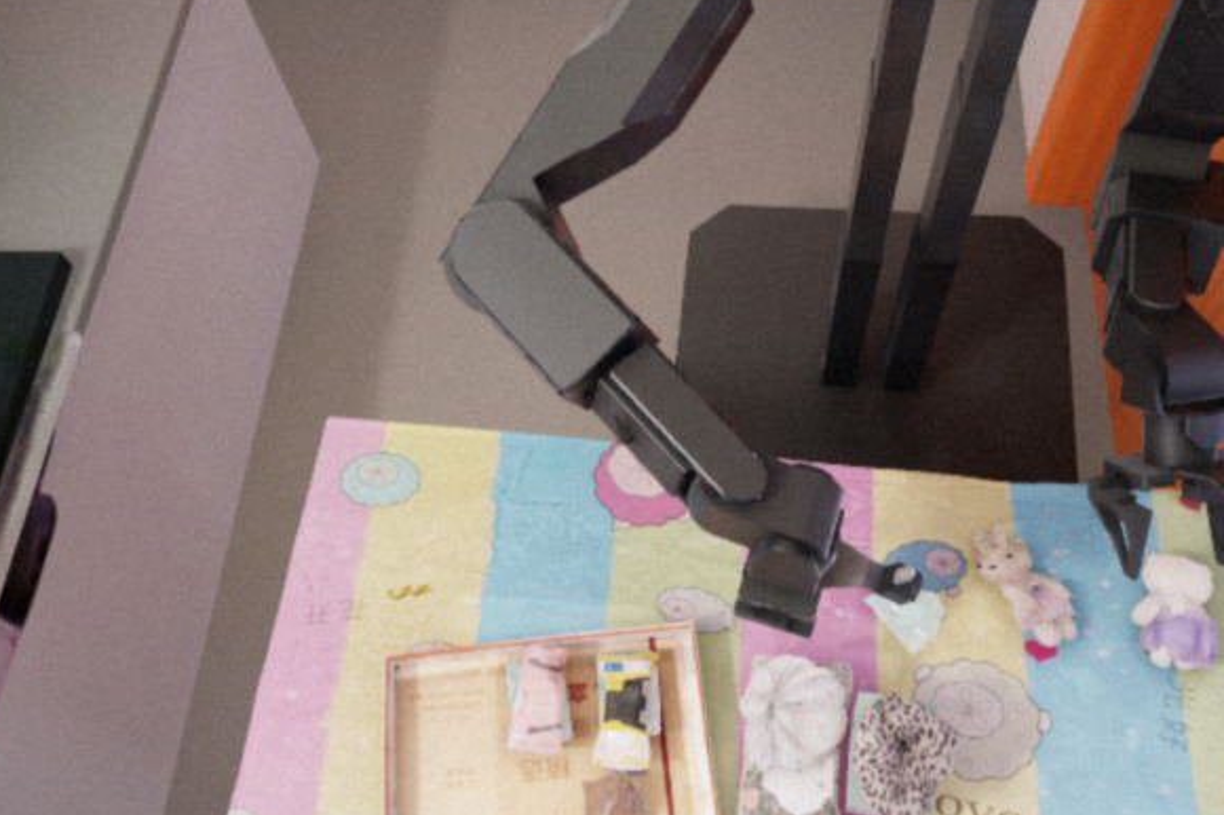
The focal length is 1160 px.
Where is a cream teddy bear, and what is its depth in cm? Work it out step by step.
Pixel: (1184, 647)
Edge pixels: (1174, 555), (1174, 664)
Size in pixels = 664 - 555 = 109 px
True size: about 9.9 cm
Distance from the camera = focal length * true size / size in pixels = 1160 * 9.9 / 109 = 105.4 cm
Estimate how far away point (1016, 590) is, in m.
1.092
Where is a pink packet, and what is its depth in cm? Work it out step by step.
Pixel: (534, 680)
Edge pixels: (533, 753), (542, 644)
Size in pixels = sqrt((542 - 533)^2 + (753 - 644)^2) = 109 px
True size: about 10.2 cm
Distance from the camera = focal length * true size / size in pixels = 1160 * 10.2 / 109 = 108.6 cm
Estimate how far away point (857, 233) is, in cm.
147.2
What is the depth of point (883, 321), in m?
1.869
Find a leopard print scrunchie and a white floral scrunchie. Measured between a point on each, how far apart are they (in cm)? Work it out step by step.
Leopard print scrunchie: pixel (908, 771), depth: about 98.0 cm
White floral scrunchie: pixel (788, 744), depth: about 100.1 cm
Difference in the image plane: about 9.8 cm
Depth difference = 100.1 - 98.0 = 2.1 cm
Distance = sqrt(difference in the image plane^2 + depth difference^2) = sqrt(9.8^2 + 2.1^2) = 10.0 cm
